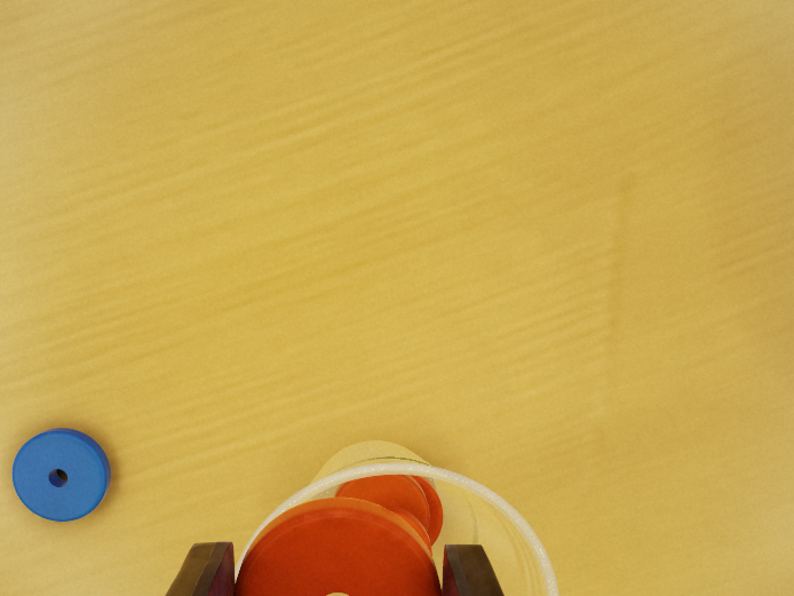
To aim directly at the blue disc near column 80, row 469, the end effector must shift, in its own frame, down.
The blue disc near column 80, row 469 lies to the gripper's left.
